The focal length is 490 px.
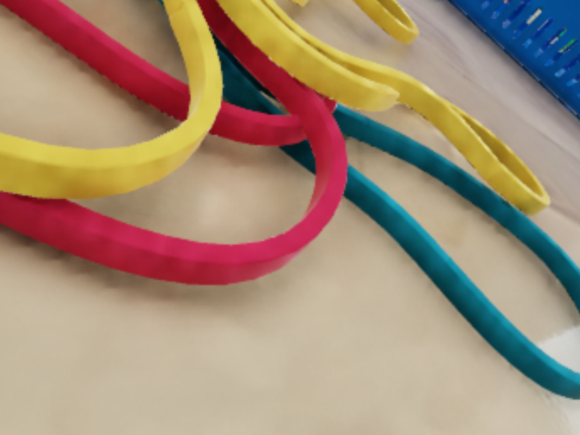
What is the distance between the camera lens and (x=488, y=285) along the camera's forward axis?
72 millimetres

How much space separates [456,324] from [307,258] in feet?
0.072

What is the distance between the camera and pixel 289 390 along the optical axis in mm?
42

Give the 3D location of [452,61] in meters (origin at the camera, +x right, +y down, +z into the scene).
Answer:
(0.049, -0.048, 0.145)

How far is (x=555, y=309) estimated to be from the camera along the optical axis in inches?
3.17

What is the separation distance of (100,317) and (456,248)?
0.175 ft

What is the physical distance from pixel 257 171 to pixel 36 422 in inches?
1.33

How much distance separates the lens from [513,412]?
2.29 inches

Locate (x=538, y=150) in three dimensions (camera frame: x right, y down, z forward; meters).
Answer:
(0.069, -0.019, 0.137)

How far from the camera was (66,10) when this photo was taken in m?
0.047

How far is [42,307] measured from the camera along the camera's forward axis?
0.112 feet

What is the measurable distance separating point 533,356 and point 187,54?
0.053 meters

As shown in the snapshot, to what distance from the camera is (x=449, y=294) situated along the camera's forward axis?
63 millimetres

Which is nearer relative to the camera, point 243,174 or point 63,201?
point 63,201

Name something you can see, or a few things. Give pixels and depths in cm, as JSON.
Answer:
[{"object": "teal rubber band", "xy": [555, 260], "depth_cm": 8.5}, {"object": "yellow rubber band", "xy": [317, 56], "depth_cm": 5.2}]

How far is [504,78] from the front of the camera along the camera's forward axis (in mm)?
175
